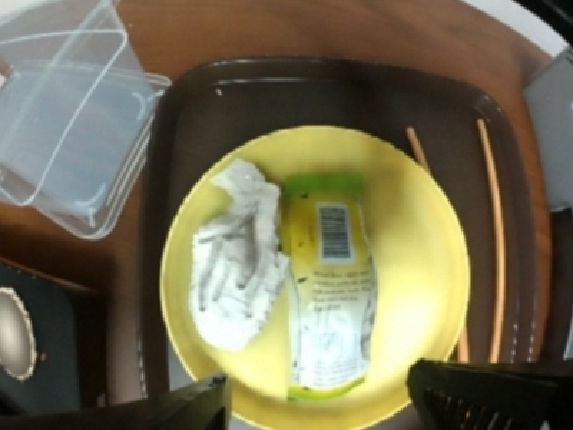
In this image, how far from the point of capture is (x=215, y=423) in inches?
2.30

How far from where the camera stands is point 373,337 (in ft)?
0.493

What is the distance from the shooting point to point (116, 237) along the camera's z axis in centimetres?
16.5

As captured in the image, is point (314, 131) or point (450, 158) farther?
point (450, 158)

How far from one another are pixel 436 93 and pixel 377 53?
0.207ft

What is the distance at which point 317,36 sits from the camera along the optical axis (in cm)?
20.6

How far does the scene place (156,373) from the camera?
0.448 feet

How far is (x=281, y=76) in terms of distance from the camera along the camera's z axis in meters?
0.186

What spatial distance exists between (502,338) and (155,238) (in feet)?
0.894

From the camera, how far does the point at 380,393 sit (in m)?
0.138

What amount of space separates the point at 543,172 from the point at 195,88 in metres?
0.340

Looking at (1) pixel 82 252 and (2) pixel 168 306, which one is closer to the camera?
(2) pixel 168 306

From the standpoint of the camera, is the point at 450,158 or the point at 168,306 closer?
the point at 168,306

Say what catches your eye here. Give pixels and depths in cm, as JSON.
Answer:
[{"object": "black bin", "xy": [70, 357], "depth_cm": 14.1}, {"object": "clear plastic bin", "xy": [66, 76], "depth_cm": 8.6}, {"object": "crumpled white tissue", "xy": [224, 255], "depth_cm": 13.9}, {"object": "wooden chopstick", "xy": [483, 136], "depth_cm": 18.0}]

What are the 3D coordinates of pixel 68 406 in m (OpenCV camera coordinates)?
(-0.183, 0.159, 0.130)

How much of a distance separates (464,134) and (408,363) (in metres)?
0.184

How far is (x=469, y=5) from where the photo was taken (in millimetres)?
244

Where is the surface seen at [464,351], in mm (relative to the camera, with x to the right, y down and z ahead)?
(128, 95, 144)
